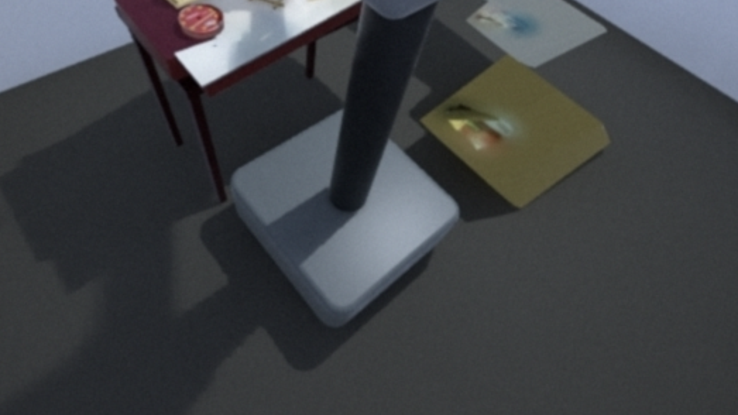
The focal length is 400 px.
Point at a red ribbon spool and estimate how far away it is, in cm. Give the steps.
Pixel: (192, 23)
Opposite edges: (179, 21), (224, 21)
Apparent span = 224 - 179 = 45 px
Actual span: about 10.6 cm
Depth = focal length * actual span / apparent span = 400 * 10.6 / 45 = 94.2 cm
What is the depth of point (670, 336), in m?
1.432
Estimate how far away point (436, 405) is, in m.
1.238
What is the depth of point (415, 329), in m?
1.352
